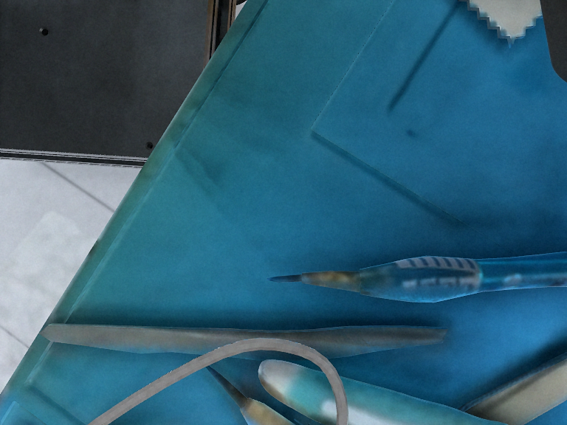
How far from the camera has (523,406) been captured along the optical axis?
0.105 m

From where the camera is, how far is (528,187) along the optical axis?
0.374 feet

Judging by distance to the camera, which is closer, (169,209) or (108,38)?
(169,209)

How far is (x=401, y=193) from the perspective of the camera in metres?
0.117

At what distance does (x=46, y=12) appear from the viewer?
18.14 inches

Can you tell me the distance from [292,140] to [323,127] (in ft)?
0.036

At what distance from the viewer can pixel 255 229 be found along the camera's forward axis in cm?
12.0

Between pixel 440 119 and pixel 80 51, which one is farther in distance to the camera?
pixel 80 51

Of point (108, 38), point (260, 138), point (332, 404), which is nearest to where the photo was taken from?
point (332, 404)

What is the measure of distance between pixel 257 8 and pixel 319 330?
106 mm

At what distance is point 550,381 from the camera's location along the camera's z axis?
0.347 feet

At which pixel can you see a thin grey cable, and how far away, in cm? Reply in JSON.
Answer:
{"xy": [151, 388], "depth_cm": 9.3}

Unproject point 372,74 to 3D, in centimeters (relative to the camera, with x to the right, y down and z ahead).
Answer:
(2.9, -4.5, 11.9)

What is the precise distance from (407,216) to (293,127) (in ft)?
0.155

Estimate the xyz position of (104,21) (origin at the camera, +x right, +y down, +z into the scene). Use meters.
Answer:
(-0.224, -0.240, 0.454)

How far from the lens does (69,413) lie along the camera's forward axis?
124 mm

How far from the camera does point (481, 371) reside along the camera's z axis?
114mm

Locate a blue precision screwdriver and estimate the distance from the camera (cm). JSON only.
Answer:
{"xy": [435, 277], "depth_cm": 10.1}

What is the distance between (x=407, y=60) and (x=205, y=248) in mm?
90
